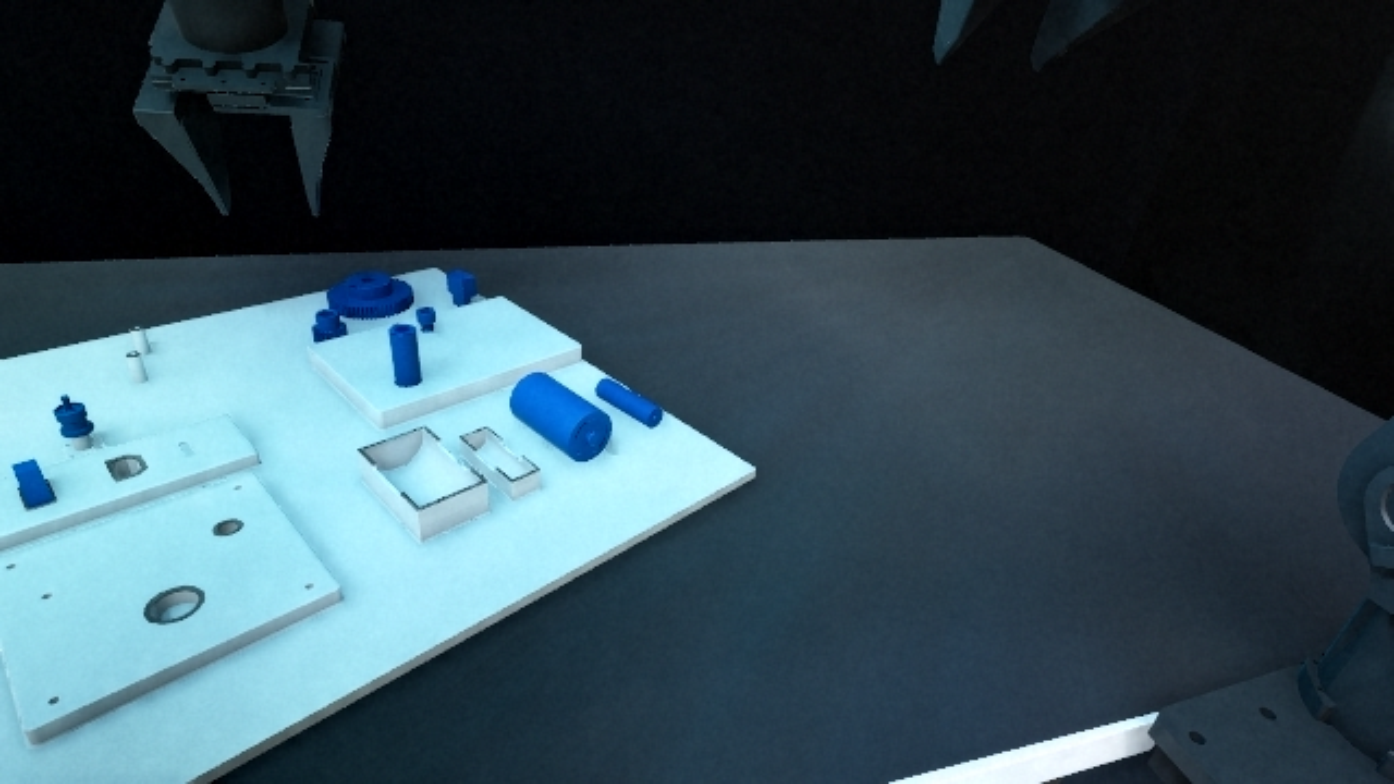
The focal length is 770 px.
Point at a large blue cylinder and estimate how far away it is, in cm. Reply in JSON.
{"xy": [567, 410], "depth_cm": 43.8}
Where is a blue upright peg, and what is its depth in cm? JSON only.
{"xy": [412, 377], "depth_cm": 47.8}
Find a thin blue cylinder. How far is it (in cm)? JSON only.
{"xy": [610, 393], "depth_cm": 49.8}
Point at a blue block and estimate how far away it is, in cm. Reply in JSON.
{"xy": [31, 480], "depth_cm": 36.5}
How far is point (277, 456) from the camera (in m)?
0.431
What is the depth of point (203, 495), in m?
0.384
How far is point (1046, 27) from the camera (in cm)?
48.8
